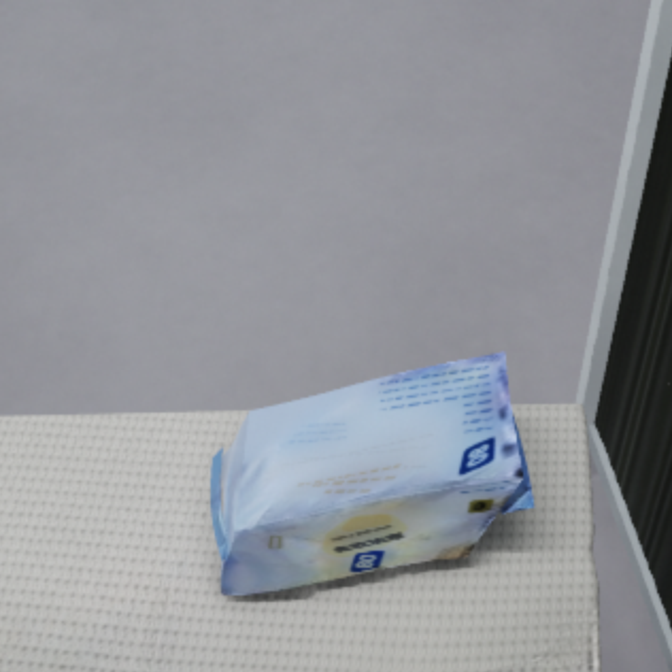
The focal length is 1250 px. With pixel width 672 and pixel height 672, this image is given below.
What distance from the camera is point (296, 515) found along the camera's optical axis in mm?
937

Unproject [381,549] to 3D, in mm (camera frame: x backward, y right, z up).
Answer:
(-971, 35, -164)

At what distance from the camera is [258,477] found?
964 mm

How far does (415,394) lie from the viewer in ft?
3.288

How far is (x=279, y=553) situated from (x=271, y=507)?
0.129 ft

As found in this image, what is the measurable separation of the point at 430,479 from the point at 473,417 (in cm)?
7.0

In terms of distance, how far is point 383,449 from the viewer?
96.7 cm

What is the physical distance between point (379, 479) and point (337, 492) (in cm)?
3.4

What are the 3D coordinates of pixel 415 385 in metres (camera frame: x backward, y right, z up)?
(-1.008, 0.064, -0.040)

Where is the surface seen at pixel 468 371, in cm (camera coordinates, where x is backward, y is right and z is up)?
(-101.6, 10.8, -2.8)

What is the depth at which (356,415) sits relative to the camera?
991 millimetres

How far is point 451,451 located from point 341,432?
8.7 cm

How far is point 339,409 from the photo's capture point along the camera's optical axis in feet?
3.271

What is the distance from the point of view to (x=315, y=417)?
993 mm

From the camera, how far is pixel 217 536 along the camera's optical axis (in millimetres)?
971

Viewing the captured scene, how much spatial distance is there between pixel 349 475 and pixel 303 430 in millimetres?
58

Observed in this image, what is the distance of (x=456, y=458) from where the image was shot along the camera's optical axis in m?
0.958
